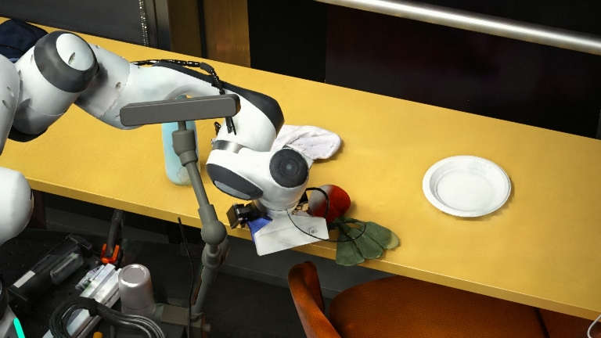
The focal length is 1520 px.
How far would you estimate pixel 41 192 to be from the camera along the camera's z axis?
3.329 metres

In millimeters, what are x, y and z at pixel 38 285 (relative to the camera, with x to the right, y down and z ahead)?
(-435, 195, 2524)

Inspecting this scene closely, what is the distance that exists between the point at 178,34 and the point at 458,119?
2.250ft

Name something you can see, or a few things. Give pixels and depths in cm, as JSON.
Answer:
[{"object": "white plate", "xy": [449, 194], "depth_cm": 296.6}, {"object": "metal cup", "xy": [132, 296], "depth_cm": 249.1}]

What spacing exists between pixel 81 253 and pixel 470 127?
0.929m

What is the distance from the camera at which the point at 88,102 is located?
2.489 meters

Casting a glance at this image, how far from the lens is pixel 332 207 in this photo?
287.1 cm

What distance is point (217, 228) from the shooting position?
2.183 meters

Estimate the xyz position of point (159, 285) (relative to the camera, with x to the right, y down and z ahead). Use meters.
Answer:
(-0.241, 0.198, 2.587)

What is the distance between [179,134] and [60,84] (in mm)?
258

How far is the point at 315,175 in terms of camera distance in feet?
9.889

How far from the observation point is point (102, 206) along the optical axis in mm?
3818

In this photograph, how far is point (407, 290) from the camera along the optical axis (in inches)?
125.45

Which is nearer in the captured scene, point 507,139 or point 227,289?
point 507,139

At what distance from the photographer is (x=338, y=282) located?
3.764m

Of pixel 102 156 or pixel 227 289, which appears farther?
pixel 227 289

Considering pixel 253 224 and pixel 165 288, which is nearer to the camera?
pixel 165 288

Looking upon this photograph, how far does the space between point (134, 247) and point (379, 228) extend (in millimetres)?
498
